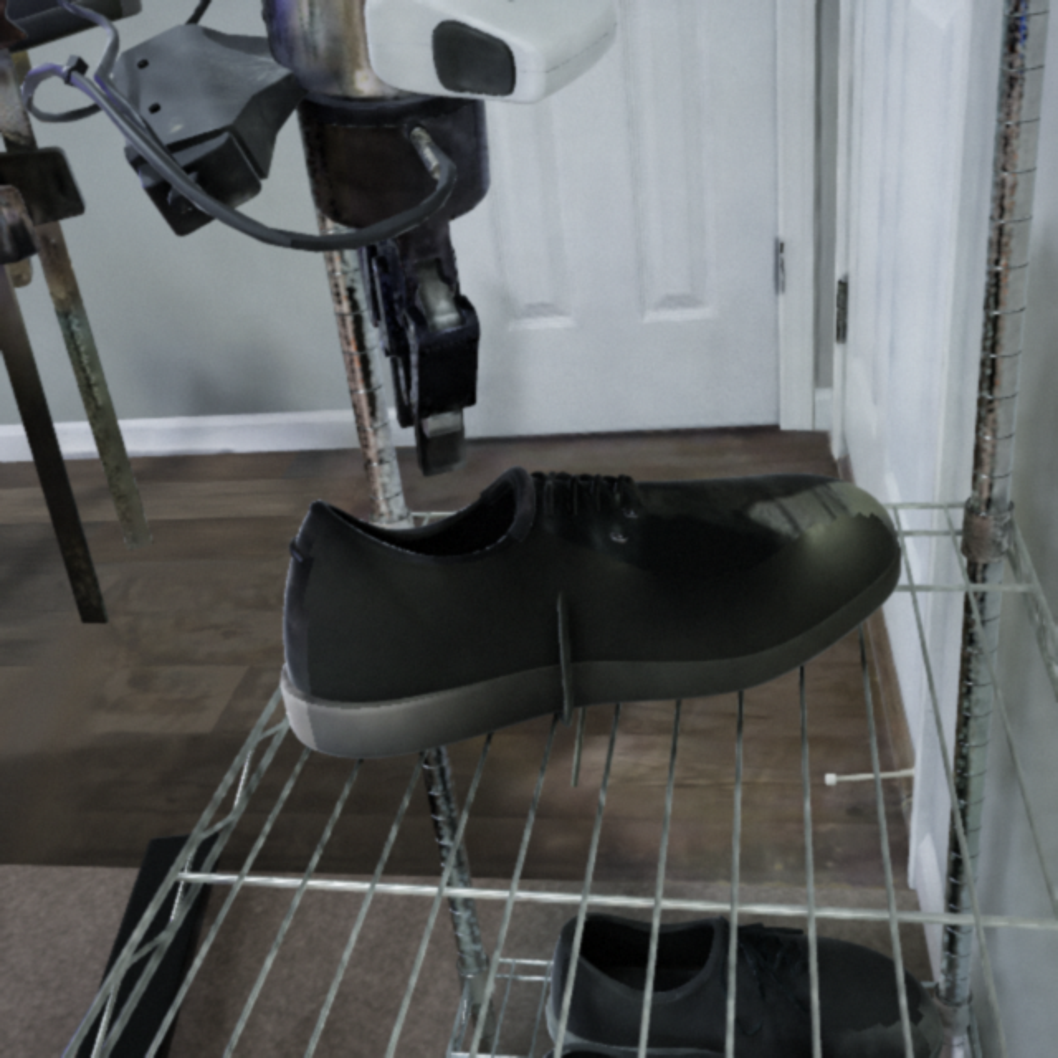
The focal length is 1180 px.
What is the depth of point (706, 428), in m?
2.261
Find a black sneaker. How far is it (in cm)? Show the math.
Pixel: (586, 600)
Endpoints: (284, 620), (847, 633)
Size in pixels = √((847 - 284)² + (633 - 620)²) = 563 px
Real size ≈ 27.7 cm
Distance = focal length × real size / size in pixels = 1180 × 27.7 / 563 = 58.1 cm
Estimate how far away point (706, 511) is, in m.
0.577
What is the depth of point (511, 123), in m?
2.029
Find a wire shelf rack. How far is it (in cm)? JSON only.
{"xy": [996, 452], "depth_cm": 68.6}
